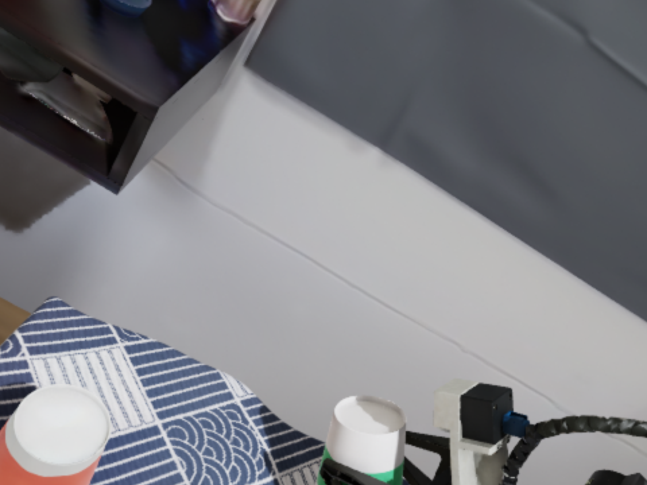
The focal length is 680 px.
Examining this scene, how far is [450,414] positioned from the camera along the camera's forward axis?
0.438m

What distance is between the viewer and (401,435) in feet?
1.614

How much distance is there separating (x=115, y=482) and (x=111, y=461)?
17mm

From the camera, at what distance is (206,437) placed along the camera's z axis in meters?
0.564

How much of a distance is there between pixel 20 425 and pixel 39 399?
20 millimetres

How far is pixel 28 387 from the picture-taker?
0.523 meters

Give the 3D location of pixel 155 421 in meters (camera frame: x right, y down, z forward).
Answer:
(-0.132, 0.142, 0.554)

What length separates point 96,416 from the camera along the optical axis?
43.7 cm

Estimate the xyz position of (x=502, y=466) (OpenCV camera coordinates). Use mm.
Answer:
(115, 145, 428)

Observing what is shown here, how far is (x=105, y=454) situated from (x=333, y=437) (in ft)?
0.553

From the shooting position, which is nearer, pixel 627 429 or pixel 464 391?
pixel 627 429

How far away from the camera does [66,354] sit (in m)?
0.555

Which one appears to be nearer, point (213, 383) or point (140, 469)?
point (140, 469)

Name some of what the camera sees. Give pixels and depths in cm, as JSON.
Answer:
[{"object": "red paper cup", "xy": [46, 441], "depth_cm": 41.2}]

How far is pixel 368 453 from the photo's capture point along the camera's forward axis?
482 millimetres

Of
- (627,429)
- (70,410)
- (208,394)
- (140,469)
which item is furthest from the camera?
(208,394)

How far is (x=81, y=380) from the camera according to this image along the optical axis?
0.548m

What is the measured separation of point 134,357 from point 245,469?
13.2 cm
